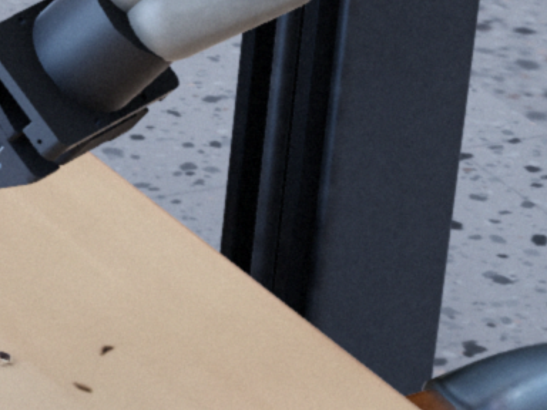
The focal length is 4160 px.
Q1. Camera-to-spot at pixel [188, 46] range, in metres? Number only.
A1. 1.8

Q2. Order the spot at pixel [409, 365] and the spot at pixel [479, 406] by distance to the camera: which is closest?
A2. spot at pixel [479, 406]

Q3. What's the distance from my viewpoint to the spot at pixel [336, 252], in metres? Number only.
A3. 2.6

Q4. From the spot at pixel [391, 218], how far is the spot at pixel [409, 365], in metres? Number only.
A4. 0.1

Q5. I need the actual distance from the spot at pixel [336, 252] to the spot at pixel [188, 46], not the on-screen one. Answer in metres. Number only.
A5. 0.7

